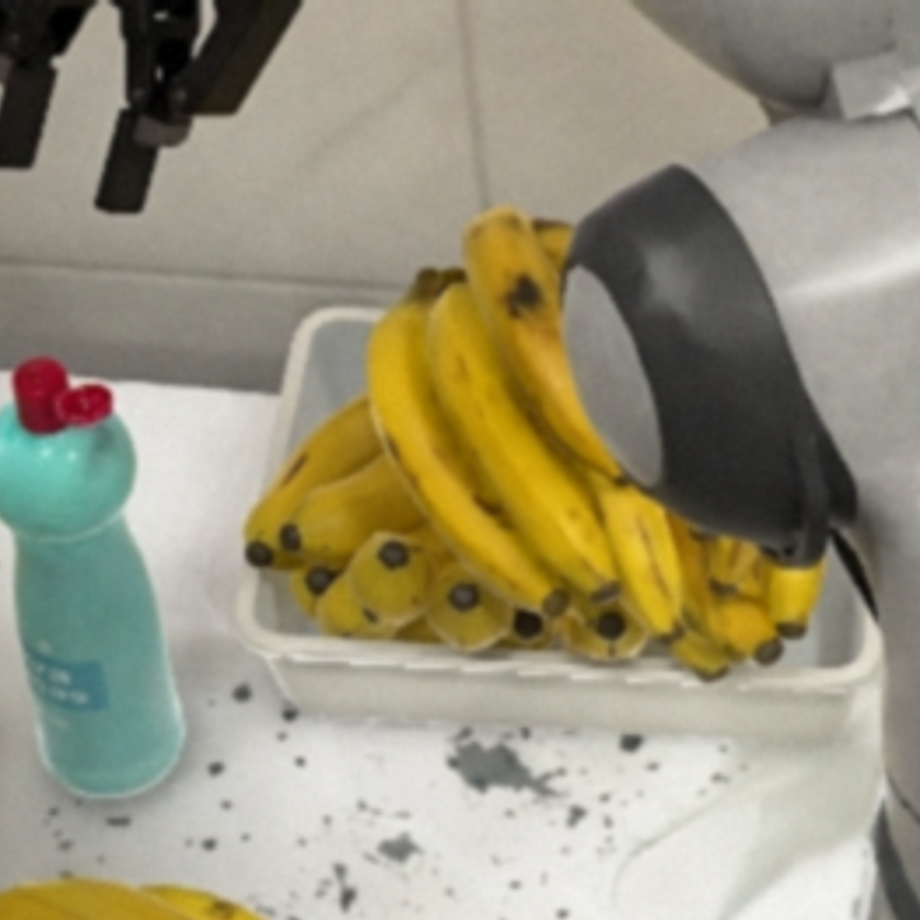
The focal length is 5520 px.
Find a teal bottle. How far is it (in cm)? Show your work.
Location: (75, 676)
Endpoints: (14, 607), (149, 583)
Apparent span = √((149 − 14)² + (607 − 583)²) = 137 px
True span ≈ 5.8 cm
Distance from the camera = focal length × true span / apparent span = 5520 × 5.8 / 137 = 233.7 cm
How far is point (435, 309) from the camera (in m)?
2.331
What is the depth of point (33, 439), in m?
2.261
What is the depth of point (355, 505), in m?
2.380
